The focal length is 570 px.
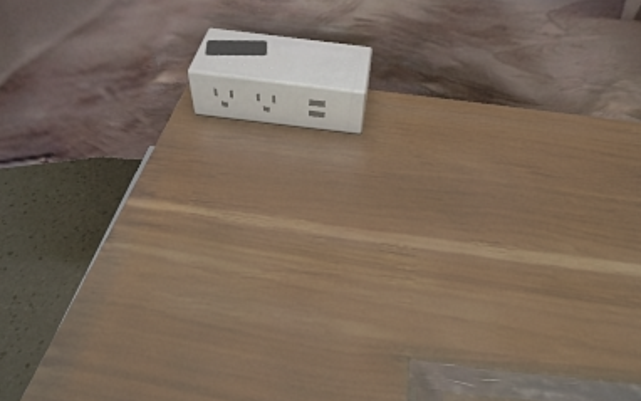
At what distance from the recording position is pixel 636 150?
47.6cm

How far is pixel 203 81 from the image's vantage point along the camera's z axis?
45.8 cm

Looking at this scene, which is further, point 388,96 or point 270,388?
point 388,96

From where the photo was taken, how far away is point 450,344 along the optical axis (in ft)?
1.15

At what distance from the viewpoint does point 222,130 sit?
47.7 cm

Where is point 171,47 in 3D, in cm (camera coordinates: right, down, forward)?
(-13.2, -13.7, 52.5)

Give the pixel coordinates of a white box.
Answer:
(254, 84)

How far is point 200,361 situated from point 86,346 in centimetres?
6.7

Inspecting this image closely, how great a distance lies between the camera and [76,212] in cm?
154.6

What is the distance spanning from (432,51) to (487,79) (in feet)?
0.18

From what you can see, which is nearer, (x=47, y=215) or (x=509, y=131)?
(x=509, y=131)

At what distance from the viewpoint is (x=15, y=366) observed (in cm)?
126.2

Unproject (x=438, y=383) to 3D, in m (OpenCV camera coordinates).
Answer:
(0.070, 0.107, 0.334)

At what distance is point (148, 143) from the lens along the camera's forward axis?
0.64m

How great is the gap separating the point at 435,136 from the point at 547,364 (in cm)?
21.1

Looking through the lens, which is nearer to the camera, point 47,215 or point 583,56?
point 583,56

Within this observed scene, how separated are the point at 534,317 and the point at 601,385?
0.06 meters

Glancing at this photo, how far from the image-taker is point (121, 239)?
400 millimetres
